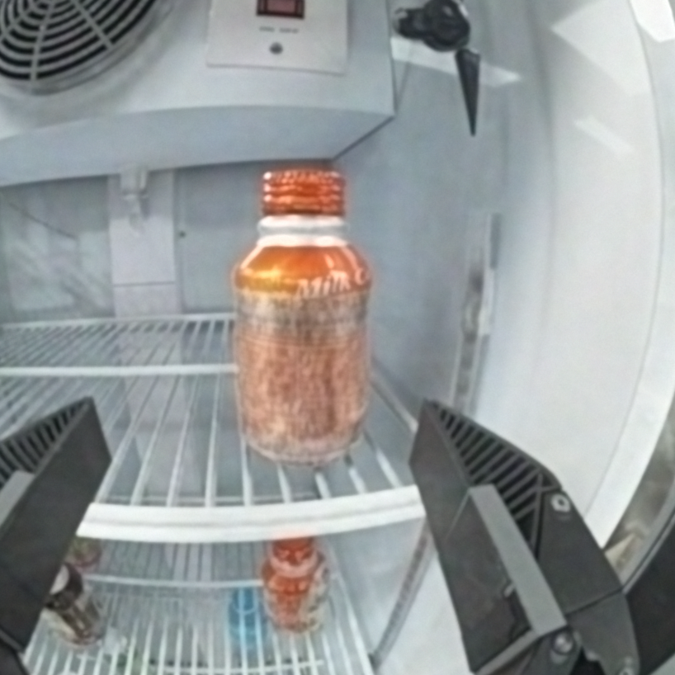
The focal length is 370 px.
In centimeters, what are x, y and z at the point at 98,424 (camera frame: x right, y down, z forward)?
(-7.1, 2.7, 9.2)

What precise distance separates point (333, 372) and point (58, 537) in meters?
0.11

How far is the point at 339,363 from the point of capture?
14.7cm

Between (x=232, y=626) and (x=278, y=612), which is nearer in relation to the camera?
(x=278, y=612)

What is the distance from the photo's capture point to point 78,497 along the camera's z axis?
2.95 inches

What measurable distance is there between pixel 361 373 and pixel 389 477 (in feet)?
0.17

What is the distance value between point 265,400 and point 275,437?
0.060 feet

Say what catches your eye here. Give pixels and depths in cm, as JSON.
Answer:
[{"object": "orange capped bottle", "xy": [315, 328], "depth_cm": 13.8}]

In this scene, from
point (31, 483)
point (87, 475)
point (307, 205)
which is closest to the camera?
point (31, 483)

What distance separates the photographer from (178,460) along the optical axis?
0.16 metres

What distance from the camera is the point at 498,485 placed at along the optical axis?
0.07m

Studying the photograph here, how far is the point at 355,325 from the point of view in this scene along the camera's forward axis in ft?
0.48

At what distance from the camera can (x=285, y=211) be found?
0.14m

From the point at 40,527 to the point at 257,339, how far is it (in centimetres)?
10.5

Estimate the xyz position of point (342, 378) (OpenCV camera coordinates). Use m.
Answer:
(0.002, 0.017, 0.151)

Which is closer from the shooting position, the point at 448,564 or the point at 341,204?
the point at 448,564

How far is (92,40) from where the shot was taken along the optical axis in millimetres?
157

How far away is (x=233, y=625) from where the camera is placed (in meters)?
0.39
